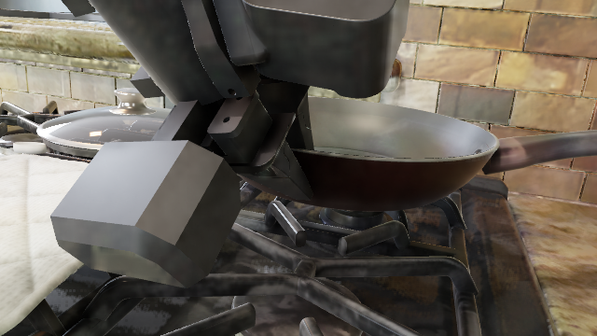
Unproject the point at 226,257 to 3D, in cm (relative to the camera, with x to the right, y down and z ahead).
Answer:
(-6.7, 8.2, 43.0)

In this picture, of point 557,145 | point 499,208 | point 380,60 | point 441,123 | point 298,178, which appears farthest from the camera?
point 499,208

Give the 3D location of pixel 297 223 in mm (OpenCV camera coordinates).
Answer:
(-1, 41, 348)

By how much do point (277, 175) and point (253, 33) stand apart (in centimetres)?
9.0

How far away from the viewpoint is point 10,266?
23.8cm

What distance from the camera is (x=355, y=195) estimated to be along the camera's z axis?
0.249 metres

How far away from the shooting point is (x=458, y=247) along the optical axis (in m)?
0.385

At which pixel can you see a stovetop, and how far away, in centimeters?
(301,282), 27.4 centimeters

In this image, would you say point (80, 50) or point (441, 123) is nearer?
point (441, 123)

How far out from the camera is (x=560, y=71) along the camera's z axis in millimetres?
596

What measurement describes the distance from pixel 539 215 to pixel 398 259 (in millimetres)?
354

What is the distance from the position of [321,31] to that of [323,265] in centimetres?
18.9

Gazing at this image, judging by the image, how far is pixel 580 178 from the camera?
623mm

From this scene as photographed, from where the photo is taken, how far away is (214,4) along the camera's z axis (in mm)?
148

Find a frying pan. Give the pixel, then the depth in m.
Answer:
(361, 172), 0.235 m

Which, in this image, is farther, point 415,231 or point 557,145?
point 415,231

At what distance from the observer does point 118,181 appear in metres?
0.154

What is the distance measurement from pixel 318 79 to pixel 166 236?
6.9 cm

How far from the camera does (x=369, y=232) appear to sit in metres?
0.343
